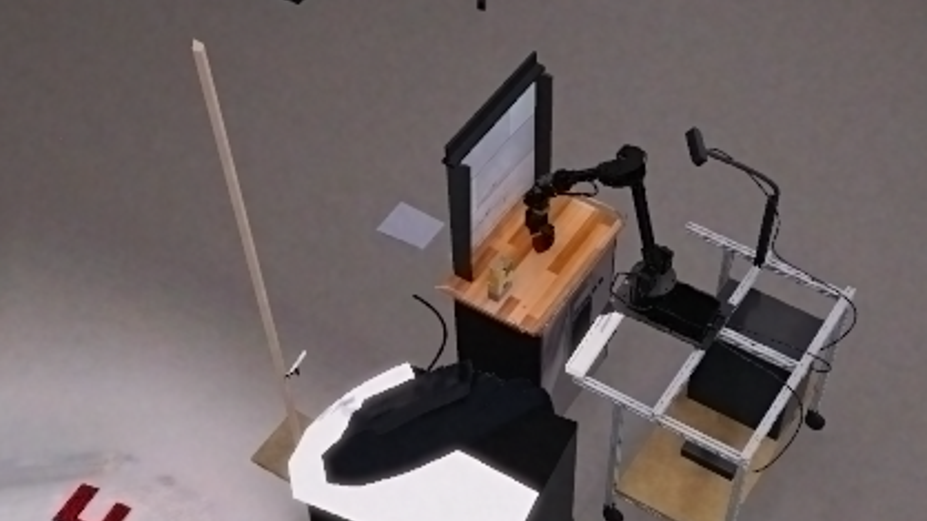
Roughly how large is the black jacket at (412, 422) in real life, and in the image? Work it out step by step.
Physical span: about 46.1 cm
Endpoints: (324, 461), (522, 376)
Span in pixels = sqrt((522 - 324)^2 + (461 - 376)^2) = 215 px
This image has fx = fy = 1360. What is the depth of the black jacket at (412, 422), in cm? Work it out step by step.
Depth = focal length * physical span / span in pixels = 1360 * 46.1 / 215 = 291.6 cm
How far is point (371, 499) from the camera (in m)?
2.798
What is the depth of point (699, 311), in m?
2.946
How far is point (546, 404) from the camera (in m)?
2.955
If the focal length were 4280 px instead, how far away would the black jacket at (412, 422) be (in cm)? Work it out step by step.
Depth = focal length * physical span / span in pixels = 4280 * 46.1 / 215 = 917.7 cm
